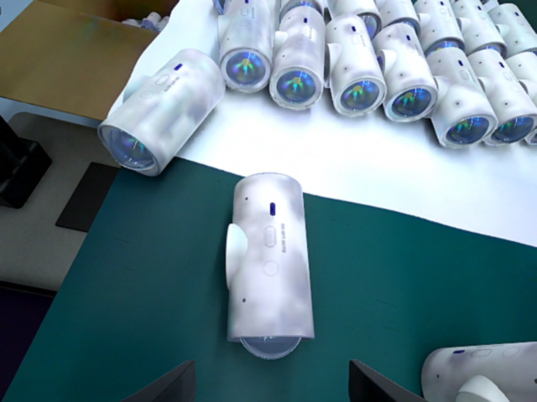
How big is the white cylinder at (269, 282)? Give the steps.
Real size: about 10.4 cm
Opposite edges: (268, 172), (270, 359)
Size in pixels = sqrt((270 - 268)^2 + (359 - 172)^2) = 187 px
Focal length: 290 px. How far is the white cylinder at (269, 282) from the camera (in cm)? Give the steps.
Distance = focal length * real size / size in pixels = 290 * 10.4 / 187 = 16.1 cm
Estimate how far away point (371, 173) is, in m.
0.264
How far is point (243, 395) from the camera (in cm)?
16.7
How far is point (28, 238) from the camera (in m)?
0.696
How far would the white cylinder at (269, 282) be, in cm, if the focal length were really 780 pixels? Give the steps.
Distance = focal length * real size / size in pixels = 780 * 10.4 / 187 = 43.4 cm
